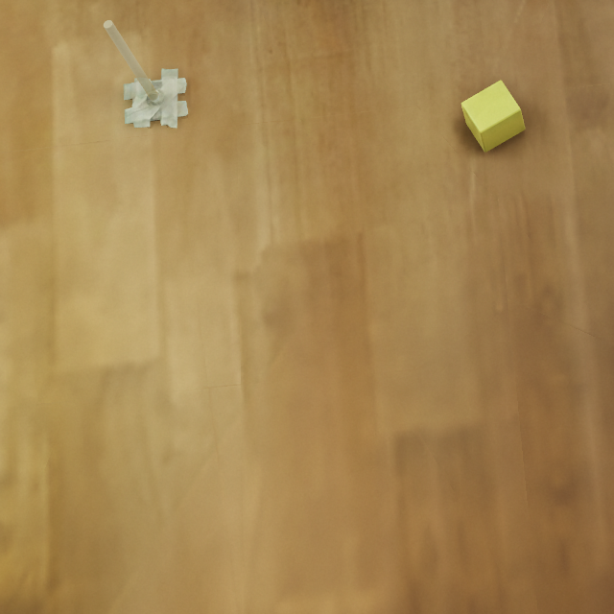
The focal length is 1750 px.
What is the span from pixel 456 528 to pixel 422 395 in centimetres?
9.6

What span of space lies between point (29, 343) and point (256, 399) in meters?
0.177

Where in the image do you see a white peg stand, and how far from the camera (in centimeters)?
(164, 94), 132.4 centimeters

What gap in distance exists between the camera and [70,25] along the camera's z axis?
1.358 metres

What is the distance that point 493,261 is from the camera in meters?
1.250

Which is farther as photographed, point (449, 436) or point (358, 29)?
point (358, 29)

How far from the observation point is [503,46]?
1.298m

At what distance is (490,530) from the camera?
3.916 feet

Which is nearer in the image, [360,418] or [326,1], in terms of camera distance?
[360,418]

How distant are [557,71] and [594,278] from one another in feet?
0.532

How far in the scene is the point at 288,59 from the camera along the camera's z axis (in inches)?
52.02

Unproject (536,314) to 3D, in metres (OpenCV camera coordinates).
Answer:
(0.162, 0.005, 1.233)

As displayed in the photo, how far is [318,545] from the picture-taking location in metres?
1.208

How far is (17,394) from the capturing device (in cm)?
127.5

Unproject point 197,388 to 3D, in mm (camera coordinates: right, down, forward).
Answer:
(-79, 58, 1255)

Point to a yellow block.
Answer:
(488, 126)

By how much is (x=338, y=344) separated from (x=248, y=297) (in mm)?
75

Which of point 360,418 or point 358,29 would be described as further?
point 358,29

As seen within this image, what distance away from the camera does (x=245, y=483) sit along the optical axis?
4.033 feet
